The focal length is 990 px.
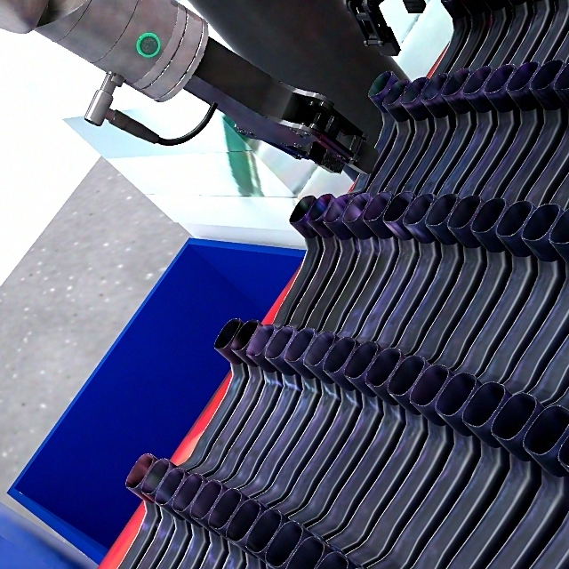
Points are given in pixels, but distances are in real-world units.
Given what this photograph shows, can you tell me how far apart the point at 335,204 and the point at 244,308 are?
1.19 m

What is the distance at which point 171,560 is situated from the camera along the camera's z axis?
0.77m

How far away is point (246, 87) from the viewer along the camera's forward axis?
1.983 ft

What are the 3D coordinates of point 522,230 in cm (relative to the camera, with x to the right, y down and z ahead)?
(16.6, -3.7, 69.1)

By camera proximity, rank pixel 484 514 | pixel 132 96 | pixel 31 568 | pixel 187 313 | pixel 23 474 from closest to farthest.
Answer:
pixel 484 514
pixel 31 568
pixel 132 96
pixel 23 474
pixel 187 313

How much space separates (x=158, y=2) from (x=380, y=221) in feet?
1.04

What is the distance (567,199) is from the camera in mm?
732

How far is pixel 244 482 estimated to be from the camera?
77.1 centimetres

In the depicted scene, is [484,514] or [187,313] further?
[187,313]

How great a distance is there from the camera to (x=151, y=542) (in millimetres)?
802

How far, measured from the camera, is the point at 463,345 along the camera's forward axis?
2.320ft

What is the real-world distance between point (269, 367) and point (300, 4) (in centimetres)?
42.5

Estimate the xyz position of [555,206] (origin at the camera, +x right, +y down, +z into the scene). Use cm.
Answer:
(18.6, -5.4, 68.3)

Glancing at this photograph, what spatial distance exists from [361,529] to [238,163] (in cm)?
96.4

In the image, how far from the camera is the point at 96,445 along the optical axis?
189.8cm

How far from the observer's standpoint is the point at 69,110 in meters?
1.77

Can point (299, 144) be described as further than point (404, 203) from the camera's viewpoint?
No
